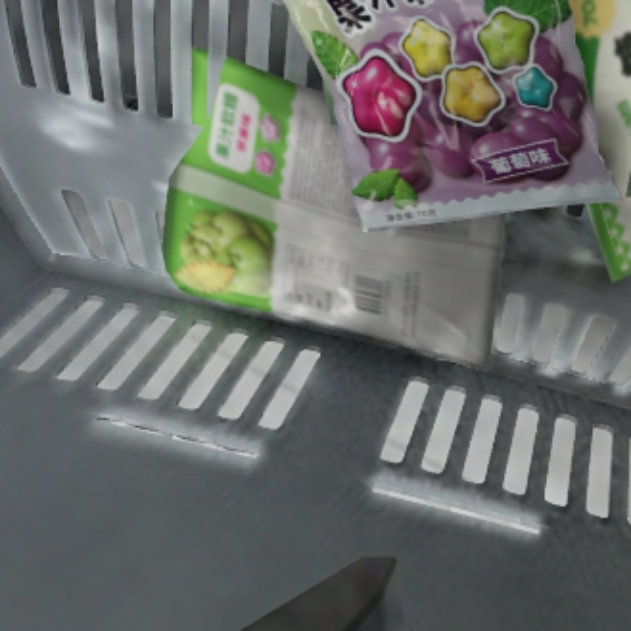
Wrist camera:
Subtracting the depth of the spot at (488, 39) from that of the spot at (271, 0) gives 6.2 cm.
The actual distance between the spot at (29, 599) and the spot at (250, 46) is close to 21.8 cm.
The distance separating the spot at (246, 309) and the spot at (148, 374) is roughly 6.3 cm.
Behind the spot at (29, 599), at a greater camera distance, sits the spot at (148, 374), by 9.8 cm.
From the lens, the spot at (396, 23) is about 34.4 cm away.
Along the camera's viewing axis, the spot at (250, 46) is 40.4 cm out.
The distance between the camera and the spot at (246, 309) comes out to 45.7 cm.
